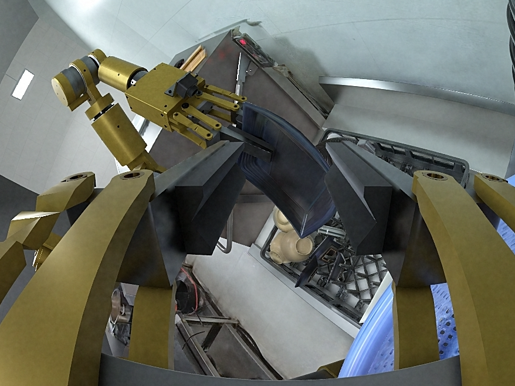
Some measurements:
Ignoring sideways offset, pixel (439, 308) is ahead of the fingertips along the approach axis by 3.5 centimetres.
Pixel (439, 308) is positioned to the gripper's right.
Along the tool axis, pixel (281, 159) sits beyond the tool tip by 19.1 centimetres.
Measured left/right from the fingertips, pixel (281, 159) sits 0.6 centimetres to the left.
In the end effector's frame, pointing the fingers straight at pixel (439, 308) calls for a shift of 14.9 centimetres to the right and 15.4 centimetres down.
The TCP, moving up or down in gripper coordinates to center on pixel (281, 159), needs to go 4.2 centimetres down.
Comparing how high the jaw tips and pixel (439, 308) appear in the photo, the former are higher.
